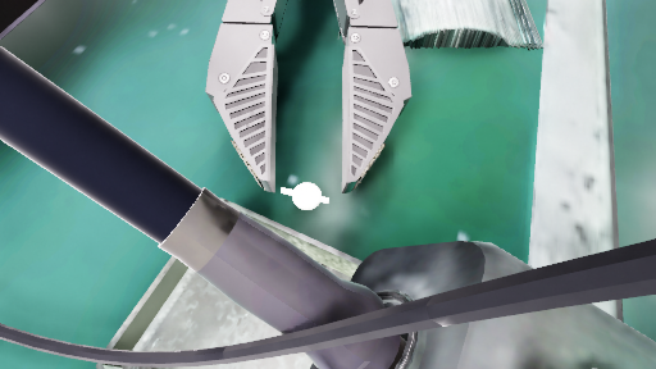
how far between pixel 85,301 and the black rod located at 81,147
12.7 centimetres.
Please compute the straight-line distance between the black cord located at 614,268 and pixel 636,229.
22.0 centimetres.
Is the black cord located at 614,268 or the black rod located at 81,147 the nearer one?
The black cord.
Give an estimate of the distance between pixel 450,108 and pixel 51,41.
25.1 centimetres.
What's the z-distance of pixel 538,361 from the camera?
9.0 centimetres.
